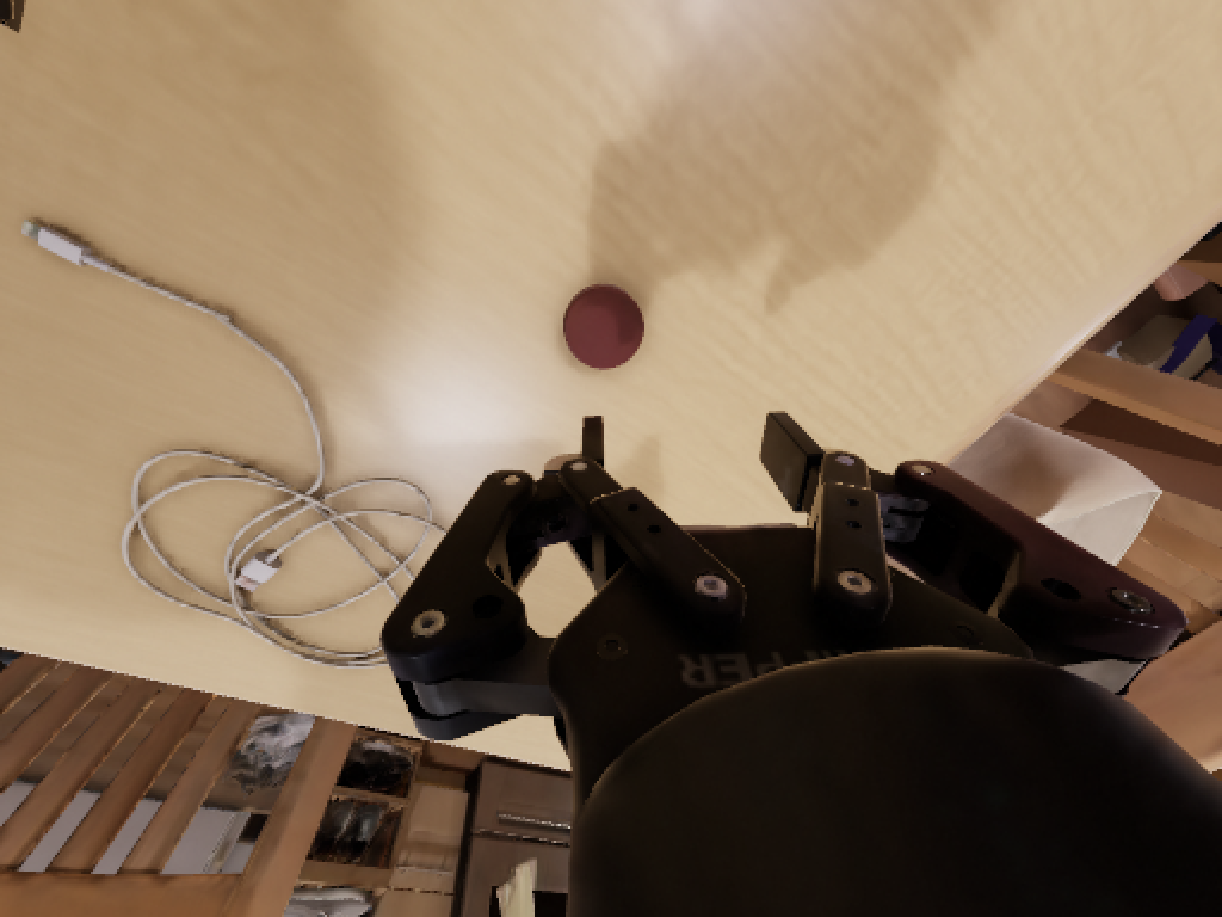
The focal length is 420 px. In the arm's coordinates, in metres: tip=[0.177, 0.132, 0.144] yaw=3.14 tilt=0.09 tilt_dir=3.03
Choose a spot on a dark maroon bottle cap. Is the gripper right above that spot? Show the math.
Dark maroon bottle cap: pixel (607, 335)
Spot straight below the gripper: (646, 375)
Error right in the picture ≈ -0.023 m
Error up in the picture ≈ 0.026 m
Picture right, in the arm's axes = (cos(yaw), sin(yaw)) = (cos(3.14), sin(3.14)) = (-1.000, 0.002)
Picture up, in the arm's axes = (-sin(yaw), cos(yaw)) = (-0.002, -1.000)
Move = error right · picture right + error up · picture up = -0.023 · (-1.000, 0.002) + 0.026 · (-0.002, -1.000) = (0.023, -0.026) m
Goal = tip + move = (0.177, 0.132) + (0.023, -0.026) = (0.200, 0.106) m
Distance to move = √(0.023² + (-0.026)²) = 0.035 m
Lined up (within 0.02 m)? 0.035 ≥ 0.02, so no
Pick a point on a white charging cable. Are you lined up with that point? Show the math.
White charging cable: pixel (68, 247)
Spot straight below the gripper: (646, 375)
Error right in the picture ≈ -0.245 m
Error up in the picture ≈ 0.070 m
Picture right, in the arm's axes = (cos(yaw), sin(yaw)) = (cos(3.14), sin(3.14)) = (-1.000, 0.002)
Picture up, in the arm's axes = (-sin(yaw), cos(yaw)) = (-0.002, -1.000)
Move = error right · picture right + error up · picture up = -0.245 · (-1.000, 0.002) + 0.070 · (-0.002, -1.000) = (0.245, -0.070) m
Goal = tip + move = (0.177, 0.132) + (0.245, -0.070) = (0.422, 0.062) m
Distance to move = √(0.245² + (-0.070)²) = 0.255 m
Lined up (within 0.02 m)? 0.255 ≥ 0.02, so no
